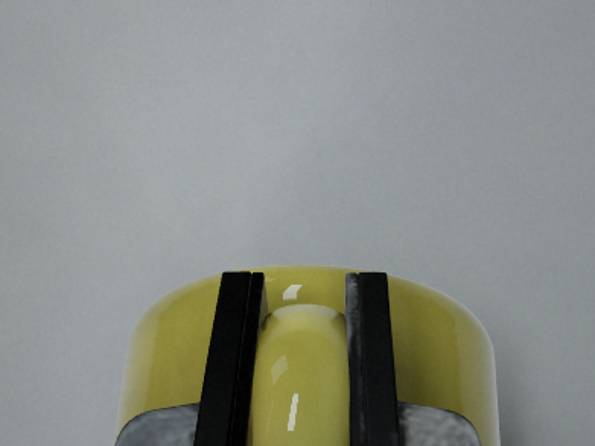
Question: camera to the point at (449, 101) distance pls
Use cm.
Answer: 27.9

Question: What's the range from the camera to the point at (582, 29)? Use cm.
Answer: 28.5

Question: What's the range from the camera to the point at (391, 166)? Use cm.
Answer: 27.3

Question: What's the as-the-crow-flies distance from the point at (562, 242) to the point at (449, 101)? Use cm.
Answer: 6.5

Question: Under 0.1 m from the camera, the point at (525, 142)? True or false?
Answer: False.

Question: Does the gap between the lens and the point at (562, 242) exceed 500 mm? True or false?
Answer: False.

